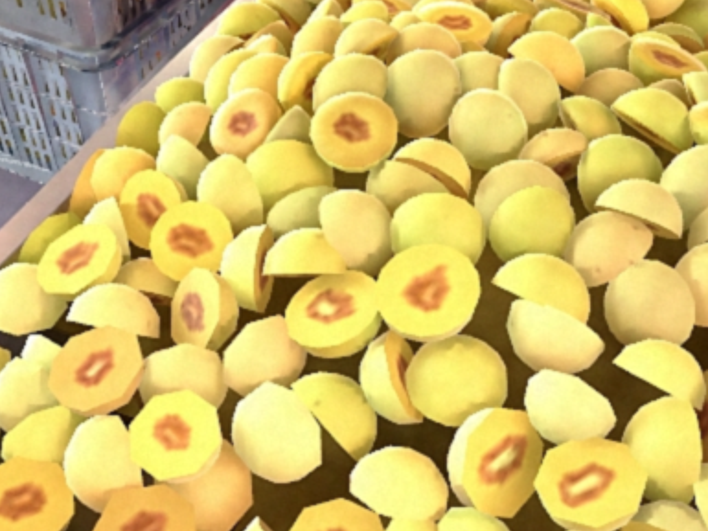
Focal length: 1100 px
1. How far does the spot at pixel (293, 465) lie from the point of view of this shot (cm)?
Maybe 67.5 cm.
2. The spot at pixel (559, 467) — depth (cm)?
Approximately 64.0 cm.
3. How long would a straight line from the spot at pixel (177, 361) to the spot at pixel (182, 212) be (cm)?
Close to 12.6 cm.
